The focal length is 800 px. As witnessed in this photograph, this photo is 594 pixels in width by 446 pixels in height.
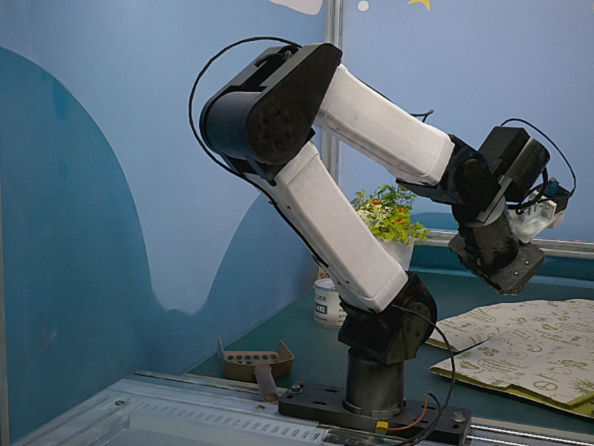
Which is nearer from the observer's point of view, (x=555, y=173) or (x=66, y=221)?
(x=66, y=221)

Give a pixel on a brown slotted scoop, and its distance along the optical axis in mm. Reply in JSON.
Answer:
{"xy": [229, 367], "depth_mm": 978}

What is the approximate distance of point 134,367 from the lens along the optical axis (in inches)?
39.59

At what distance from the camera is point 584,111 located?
4.884 ft

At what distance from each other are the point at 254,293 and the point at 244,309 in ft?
0.150

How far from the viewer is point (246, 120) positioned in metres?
0.677

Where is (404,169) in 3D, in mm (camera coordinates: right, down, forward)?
(109, -54, 816)

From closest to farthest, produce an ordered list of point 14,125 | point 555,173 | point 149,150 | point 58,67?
point 14,125 → point 58,67 → point 149,150 → point 555,173

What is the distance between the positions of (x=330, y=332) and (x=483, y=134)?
58.7 centimetres

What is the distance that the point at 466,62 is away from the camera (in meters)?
1.546

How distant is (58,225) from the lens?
0.829 meters

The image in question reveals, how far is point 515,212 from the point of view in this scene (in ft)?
3.175

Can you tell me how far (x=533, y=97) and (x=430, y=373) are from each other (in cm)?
70.9

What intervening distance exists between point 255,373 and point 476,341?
0.350m

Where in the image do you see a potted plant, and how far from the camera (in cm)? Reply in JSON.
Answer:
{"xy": [386, 219], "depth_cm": 133.1}

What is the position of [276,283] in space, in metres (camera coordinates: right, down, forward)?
(-0.037, 0.110, 1.455)

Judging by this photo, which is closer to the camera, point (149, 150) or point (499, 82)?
point (149, 150)

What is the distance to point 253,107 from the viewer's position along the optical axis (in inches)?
26.73

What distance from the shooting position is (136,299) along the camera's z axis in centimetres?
99.9
